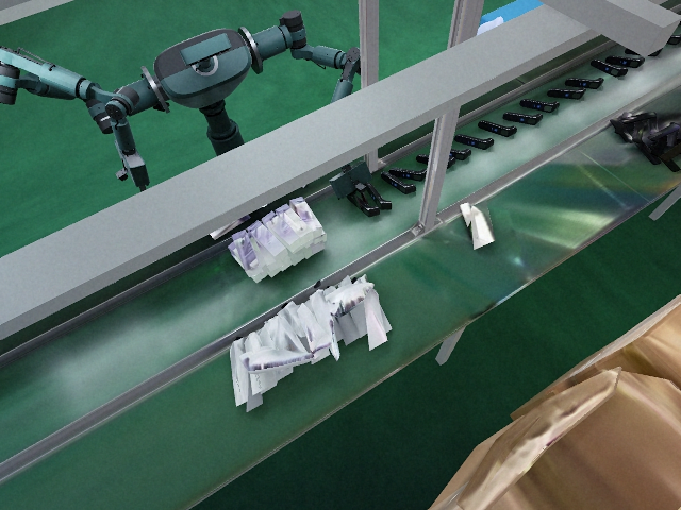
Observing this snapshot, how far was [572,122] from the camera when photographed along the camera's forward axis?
166.9 cm

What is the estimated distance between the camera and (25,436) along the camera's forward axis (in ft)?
3.88

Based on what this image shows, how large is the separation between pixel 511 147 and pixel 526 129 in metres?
0.13

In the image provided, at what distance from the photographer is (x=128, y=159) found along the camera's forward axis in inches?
45.66

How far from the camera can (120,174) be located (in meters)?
1.21

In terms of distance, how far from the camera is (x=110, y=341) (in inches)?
51.92

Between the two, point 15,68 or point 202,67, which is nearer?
point 15,68

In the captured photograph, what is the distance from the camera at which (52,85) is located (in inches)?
41.35

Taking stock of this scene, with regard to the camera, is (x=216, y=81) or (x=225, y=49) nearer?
(x=225, y=49)

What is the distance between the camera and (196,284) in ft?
4.62

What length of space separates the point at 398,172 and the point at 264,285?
0.69 metres

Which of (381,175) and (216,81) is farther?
(381,175)

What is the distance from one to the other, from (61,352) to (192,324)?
444 mm

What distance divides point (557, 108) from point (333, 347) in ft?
4.73

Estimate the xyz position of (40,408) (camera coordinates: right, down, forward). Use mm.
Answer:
(-936, 481, 1221)

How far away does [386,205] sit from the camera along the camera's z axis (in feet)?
4.86

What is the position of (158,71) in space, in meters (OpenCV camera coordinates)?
(-0.618, -0.621, 1.323)
